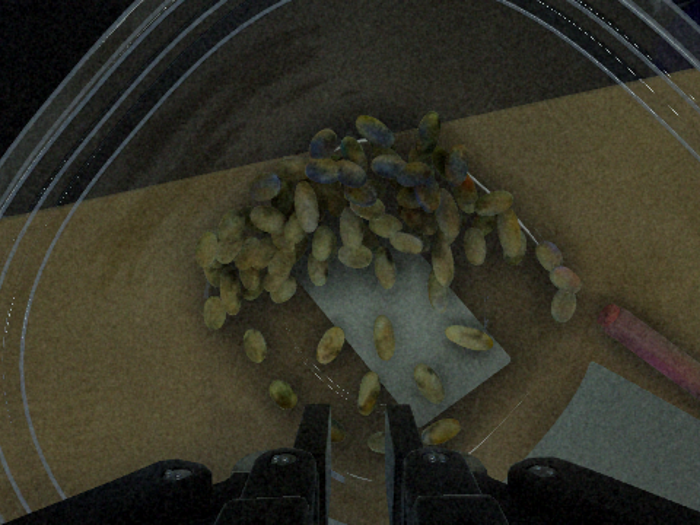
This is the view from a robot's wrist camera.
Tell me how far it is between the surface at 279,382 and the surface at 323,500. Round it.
Straight-line distance, the surface at 279,382 to the surface at 323,500: 0.11 metres.
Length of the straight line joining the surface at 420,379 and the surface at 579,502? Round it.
A straight line from the surface at 420,379 to the surface at 579,502 would be 0.13 metres long.
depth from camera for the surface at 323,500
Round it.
The surface at 323,500 appears at a camera distance of 0.10 metres.
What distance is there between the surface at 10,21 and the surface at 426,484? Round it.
The direct distance between the surface at 10,21 and the surface at 426,484 works out to 1.18 metres.
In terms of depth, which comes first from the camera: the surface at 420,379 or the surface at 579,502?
The surface at 420,379 and the surface at 579,502 differ in depth, and the closer of them is the surface at 579,502.
